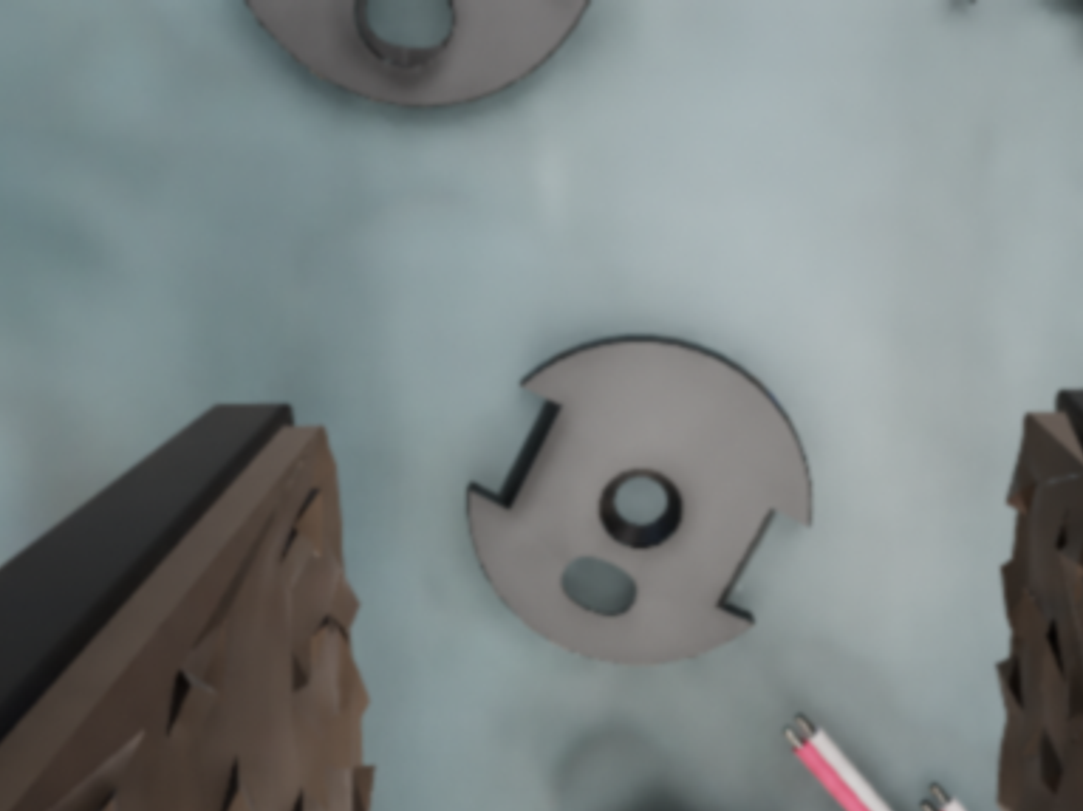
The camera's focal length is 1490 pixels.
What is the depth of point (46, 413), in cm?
10.5
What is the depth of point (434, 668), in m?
0.112
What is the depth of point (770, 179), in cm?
10.1
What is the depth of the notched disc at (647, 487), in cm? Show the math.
Actual size ≈ 2.5 cm
Edges: (567, 649), (716, 350)
Size in the image = √((716 − 567)² + (649 − 350)²) = 334 px
Depth = focal length × actual size ÷ size in the image = 1490 × 2.5 ÷ 334 = 11.2 cm
